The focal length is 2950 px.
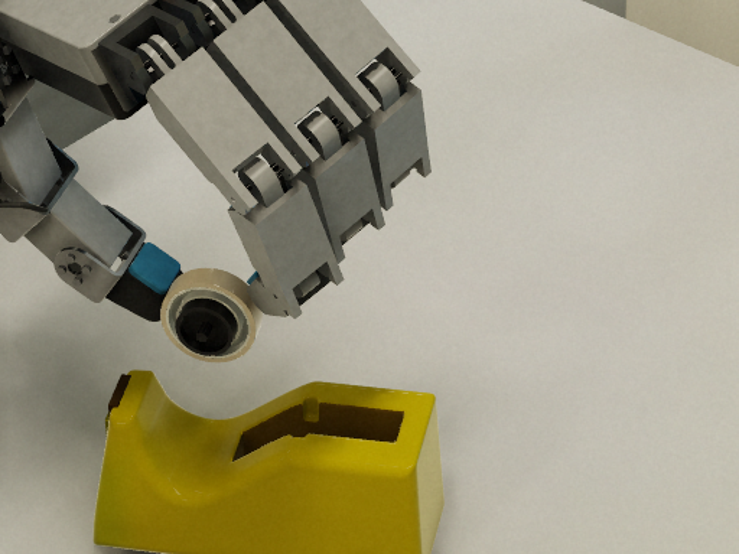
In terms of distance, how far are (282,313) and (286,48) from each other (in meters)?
0.112

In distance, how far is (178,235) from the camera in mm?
1502

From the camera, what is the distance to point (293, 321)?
1.443 m

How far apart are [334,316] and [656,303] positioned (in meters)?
0.158

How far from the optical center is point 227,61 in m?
1.138

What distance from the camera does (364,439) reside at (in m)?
1.266

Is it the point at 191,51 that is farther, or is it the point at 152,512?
the point at 152,512

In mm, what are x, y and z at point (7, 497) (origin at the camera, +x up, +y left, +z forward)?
(-100, 164, 1340)

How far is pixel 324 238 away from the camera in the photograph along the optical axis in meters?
1.161

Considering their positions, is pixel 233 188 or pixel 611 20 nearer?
pixel 233 188

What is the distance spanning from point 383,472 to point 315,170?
6.43 inches

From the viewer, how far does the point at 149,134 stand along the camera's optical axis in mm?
1577

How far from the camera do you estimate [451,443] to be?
1.365m

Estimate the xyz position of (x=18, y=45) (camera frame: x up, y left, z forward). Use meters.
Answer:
(0.094, 0.143, 1.202)

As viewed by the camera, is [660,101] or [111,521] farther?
[660,101]

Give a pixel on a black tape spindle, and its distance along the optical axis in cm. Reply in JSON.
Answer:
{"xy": [197, 318], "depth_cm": 121.3}

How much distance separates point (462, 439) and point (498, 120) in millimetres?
269

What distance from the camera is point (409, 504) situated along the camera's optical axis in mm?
1259
